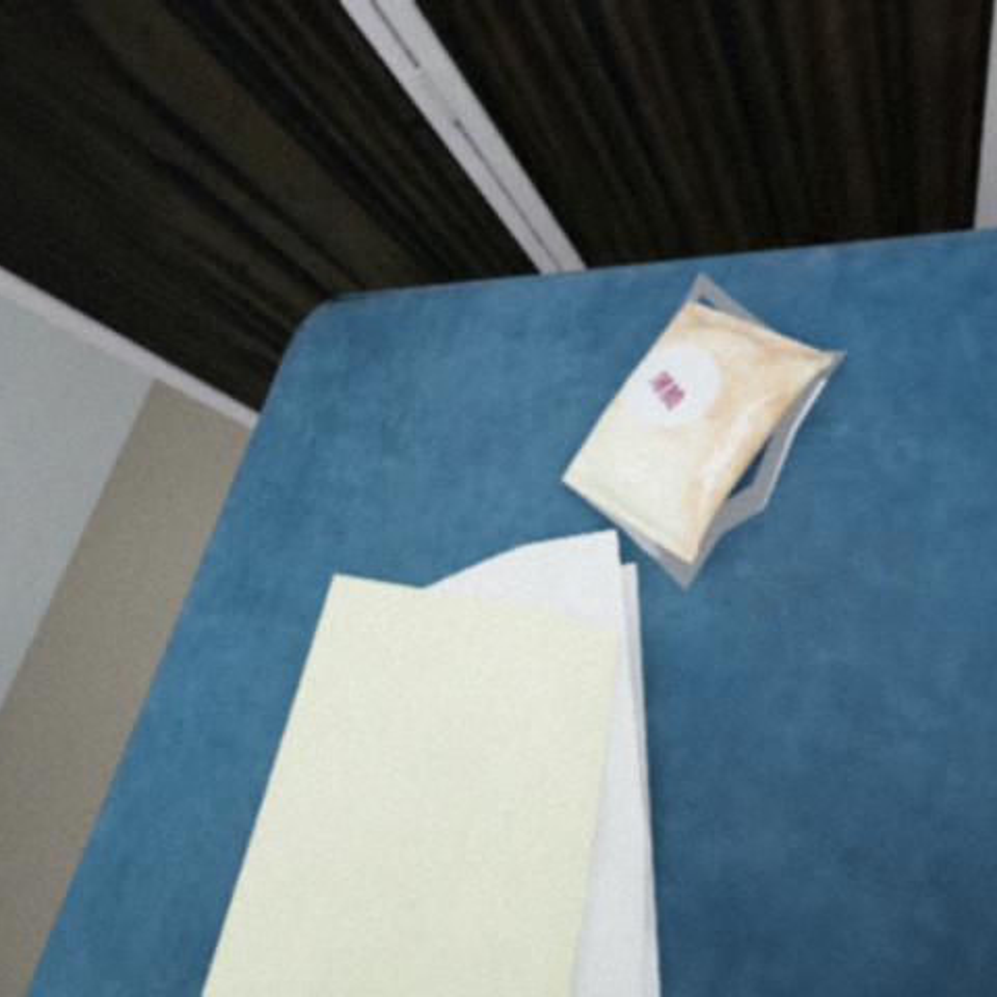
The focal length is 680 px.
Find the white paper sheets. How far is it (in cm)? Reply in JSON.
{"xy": [622, 840], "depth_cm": 31.1}
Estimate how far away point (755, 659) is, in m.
0.320
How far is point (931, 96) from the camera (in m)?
0.462
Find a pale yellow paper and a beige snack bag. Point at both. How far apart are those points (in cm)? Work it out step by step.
Pale yellow paper: pixel (474, 773), depth ~ 35.5 cm
Beige snack bag: pixel (680, 443), depth ~ 34.6 cm
Difference across the image ~ 20.1 cm
Depth difference = 35.5 - 34.6 = 0.9 cm
Total distance = sqrt(difference across the image**2 + depth difference**2) = sqrt(20.1**2 + 0.9**2) = 20.1 cm
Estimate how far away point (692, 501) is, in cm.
33.9
